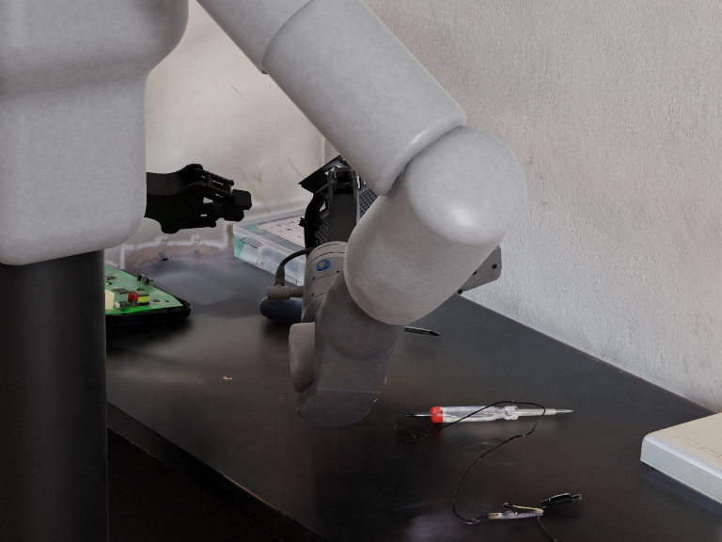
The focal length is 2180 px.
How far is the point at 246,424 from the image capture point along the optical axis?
6.365 ft

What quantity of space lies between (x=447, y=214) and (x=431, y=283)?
88 millimetres

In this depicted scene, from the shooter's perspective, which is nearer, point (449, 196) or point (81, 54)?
point (449, 196)

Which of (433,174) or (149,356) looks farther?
(149,356)

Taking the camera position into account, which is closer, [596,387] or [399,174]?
[399,174]

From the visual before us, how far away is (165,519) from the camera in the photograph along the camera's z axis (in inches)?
95.52

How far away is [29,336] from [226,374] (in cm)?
30.1

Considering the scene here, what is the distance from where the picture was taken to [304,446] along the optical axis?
1.898 meters

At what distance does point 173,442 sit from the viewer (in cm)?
189.9

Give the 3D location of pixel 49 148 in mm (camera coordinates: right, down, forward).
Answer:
(-245, -97, 1714)

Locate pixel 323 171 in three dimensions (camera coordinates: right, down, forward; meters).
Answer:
(-0.034, -0.091, 2.001)

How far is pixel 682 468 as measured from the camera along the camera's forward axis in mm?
1817

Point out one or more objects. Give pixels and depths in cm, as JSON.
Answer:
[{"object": "green circuit board", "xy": [129, 300], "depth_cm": 217.0}, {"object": "clip wire", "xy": [512, 513], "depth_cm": 176.7}]

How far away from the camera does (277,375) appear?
2.052 m

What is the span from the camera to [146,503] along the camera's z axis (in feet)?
7.885

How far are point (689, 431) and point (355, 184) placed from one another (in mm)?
360

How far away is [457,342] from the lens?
2.145 meters

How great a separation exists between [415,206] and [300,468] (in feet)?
1.503
